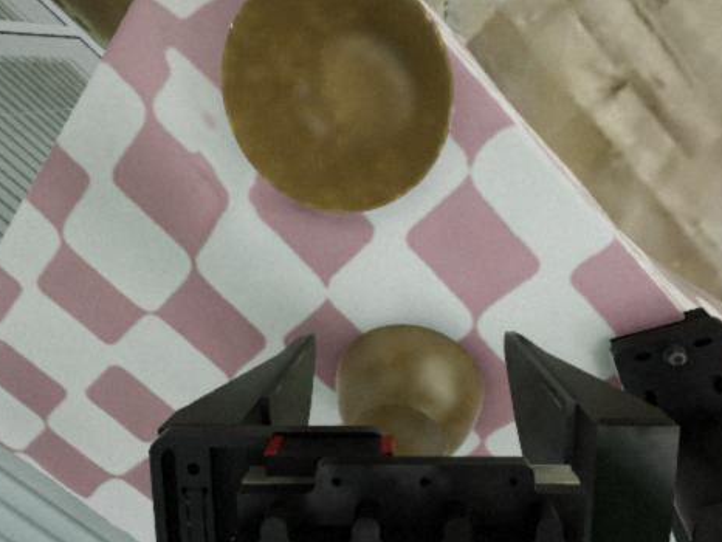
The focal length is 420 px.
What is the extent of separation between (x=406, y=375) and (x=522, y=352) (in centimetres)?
13.7

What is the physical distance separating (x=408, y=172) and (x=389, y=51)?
0.072 metres

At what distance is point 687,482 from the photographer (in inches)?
9.75

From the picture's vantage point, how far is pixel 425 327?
1.030 feet

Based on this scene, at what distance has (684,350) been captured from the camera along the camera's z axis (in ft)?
0.812

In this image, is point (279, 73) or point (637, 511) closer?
point (637, 511)

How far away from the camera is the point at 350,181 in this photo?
0.826ft

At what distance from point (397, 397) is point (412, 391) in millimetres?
11

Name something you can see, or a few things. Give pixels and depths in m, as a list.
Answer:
- brown bowl [350, 78]: 0.248 m

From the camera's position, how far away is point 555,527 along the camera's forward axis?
0.300 ft

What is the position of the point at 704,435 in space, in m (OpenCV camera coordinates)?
(0.220, 0.104, 0.257)

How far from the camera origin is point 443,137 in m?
0.201

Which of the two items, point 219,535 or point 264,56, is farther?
point 264,56

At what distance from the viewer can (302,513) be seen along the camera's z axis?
10.2 centimetres

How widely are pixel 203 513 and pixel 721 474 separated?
28.2 cm

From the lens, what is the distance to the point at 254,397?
0.442 feet

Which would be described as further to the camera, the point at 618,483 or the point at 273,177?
the point at 273,177

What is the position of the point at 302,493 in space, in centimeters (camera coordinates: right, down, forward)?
(-1.3, 5.0, 10.1)
